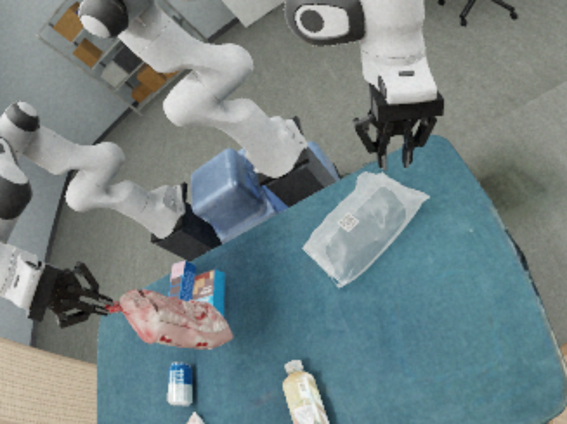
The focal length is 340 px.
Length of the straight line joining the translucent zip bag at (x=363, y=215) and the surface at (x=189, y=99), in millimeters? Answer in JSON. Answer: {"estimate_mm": 474}
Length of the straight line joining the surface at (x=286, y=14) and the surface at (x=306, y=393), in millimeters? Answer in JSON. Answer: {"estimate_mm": 644}
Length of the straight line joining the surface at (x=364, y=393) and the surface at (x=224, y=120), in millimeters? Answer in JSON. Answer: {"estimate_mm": 698}
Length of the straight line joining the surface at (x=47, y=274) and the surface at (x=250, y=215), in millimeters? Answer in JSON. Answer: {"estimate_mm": 817}
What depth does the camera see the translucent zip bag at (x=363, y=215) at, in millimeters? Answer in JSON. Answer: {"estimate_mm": 715}
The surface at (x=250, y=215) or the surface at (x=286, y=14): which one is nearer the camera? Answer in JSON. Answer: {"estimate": "surface at (x=286, y=14)"}
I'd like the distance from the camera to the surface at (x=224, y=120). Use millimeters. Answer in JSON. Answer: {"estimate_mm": 825}
